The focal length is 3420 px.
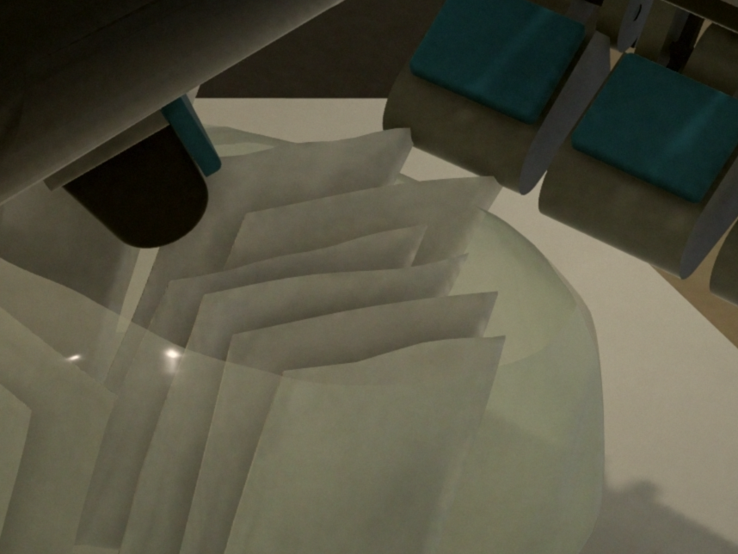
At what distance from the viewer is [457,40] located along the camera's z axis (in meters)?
0.528

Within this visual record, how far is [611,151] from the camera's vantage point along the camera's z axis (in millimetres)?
508

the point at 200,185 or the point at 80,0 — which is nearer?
the point at 80,0

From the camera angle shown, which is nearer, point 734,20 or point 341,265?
point 734,20

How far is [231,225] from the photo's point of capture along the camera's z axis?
20.04 inches

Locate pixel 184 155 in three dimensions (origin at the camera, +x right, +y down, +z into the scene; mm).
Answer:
(-26, -17, 485)

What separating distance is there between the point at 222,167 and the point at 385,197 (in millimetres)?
28

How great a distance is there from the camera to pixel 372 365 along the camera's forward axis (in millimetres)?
461

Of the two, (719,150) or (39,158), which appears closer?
(39,158)

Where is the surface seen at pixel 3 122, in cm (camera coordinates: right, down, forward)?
(-2.8, -1.2, 26.5)

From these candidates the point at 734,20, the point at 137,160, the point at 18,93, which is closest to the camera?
the point at 18,93

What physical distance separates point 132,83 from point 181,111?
197mm

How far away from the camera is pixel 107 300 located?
21.00 inches

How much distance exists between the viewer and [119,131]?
0.958ft

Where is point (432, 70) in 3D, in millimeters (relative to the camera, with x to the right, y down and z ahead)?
(10, -32, 526)

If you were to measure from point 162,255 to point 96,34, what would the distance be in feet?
0.761

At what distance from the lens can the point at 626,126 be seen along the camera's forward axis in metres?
0.510

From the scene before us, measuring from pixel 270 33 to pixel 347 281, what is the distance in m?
0.175

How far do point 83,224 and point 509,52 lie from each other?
0.232 ft

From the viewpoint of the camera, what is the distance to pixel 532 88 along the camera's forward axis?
0.523 m

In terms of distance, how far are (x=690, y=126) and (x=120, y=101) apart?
9.28 inches

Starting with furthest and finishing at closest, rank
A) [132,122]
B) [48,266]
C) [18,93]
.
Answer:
[48,266] > [132,122] > [18,93]

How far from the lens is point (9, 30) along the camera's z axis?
0.262m
